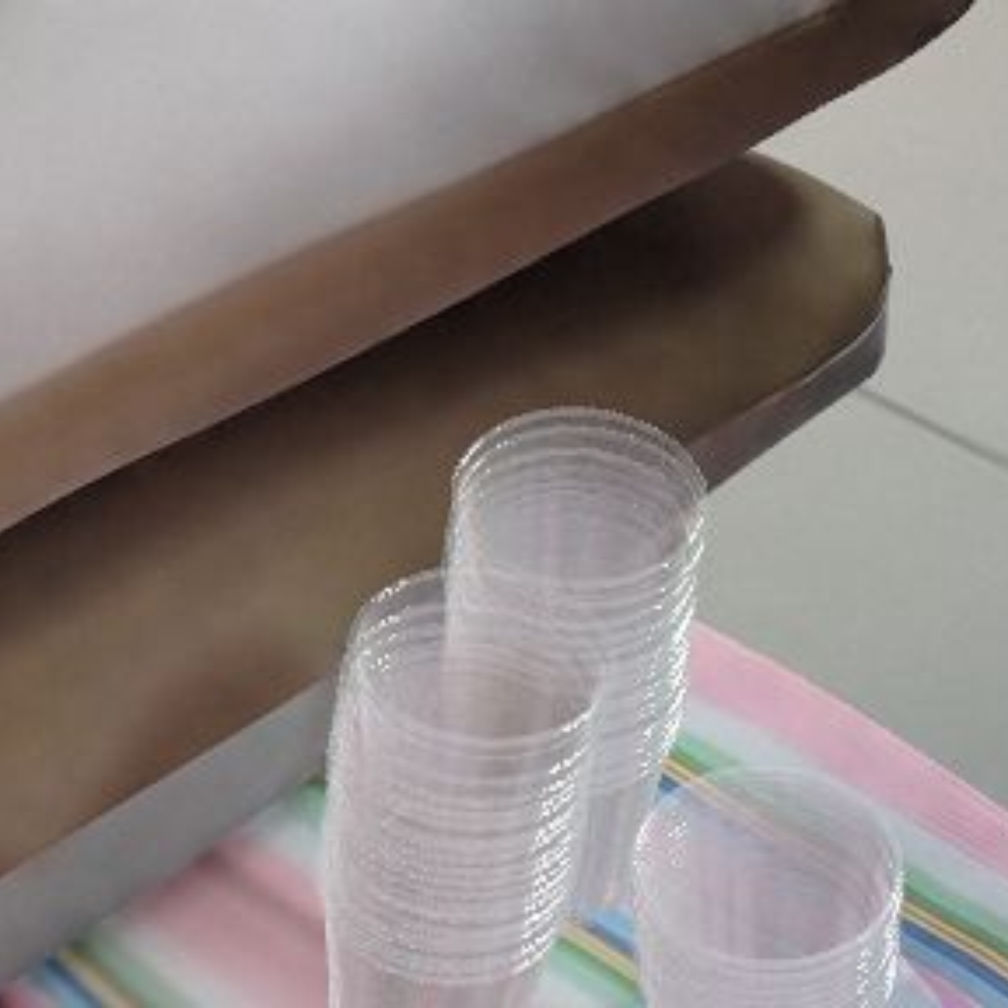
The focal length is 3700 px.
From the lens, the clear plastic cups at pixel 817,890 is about 95.5 centimeters away.
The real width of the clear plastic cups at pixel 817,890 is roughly 6.7 centimeters.
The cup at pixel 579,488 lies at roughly 100.5 centimeters from the camera.
